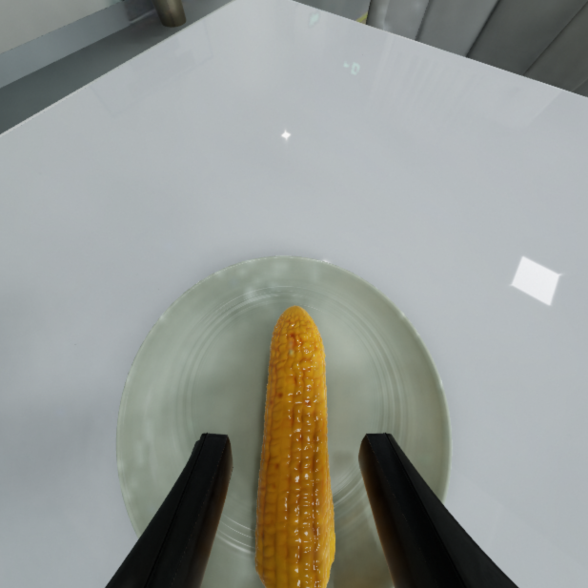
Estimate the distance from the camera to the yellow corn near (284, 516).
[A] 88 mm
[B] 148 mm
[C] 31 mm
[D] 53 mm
[A]
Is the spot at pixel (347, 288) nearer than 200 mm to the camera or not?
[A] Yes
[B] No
[A]
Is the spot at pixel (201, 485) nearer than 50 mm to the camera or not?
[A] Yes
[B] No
[B]
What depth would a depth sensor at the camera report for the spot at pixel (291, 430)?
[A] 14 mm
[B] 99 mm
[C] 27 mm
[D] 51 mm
[B]
